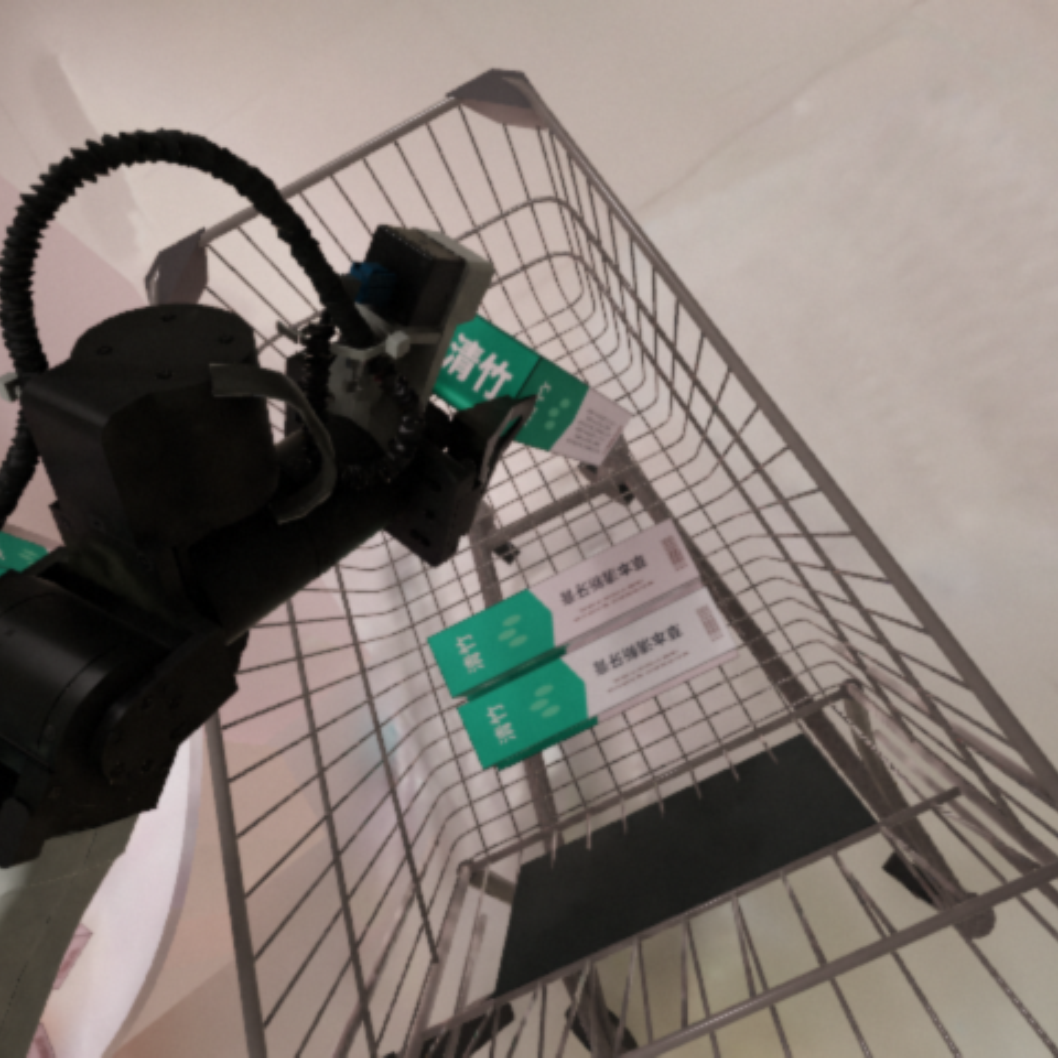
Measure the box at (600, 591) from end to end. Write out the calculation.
Actual span ≈ 21.8 cm
Edge pixels: (441, 671), (686, 549)
Apparent span = sqrt((686 - 441)^2 + (671 - 549)^2) = 274 px
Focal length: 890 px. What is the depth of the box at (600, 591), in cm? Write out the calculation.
Distance = focal length * actual span / apparent span = 890 * 21.8 / 274 = 70.8 cm
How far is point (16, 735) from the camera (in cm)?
27.6
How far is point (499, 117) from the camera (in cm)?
63.7
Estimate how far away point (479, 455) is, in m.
0.40
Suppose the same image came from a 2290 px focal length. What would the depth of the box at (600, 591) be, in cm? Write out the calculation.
Distance = focal length * actual span / apparent span = 2290 * 21.8 / 274 = 182.2 cm
